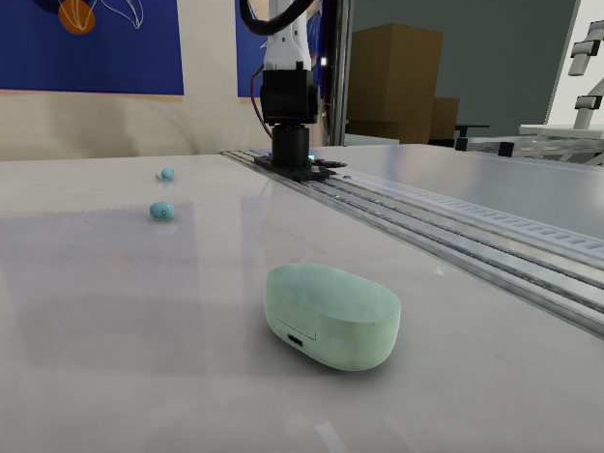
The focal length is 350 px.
* **camera depth of the spot at column 158, row 278:** 8.0 inches
* **the mint charging case at column 347, row 340 observed depth:** 4.9 inches
* **range the spot at column 346, row 300 to the mint charging case at column 347, row 340:** 0.6 inches
* **depth of the spot at column 436, row 359:** 5.7 inches
* **the spot at column 13, row 106 depth:** 26.0 inches
* **distance camera to the spot at column 240, row 182:** 19.2 inches
* **how much farther the spot at column 186, row 61 is than the spot at column 12, row 419:** 26.2 inches
* **the spot at column 346, row 300 depth (from camera):** 5.1 inches
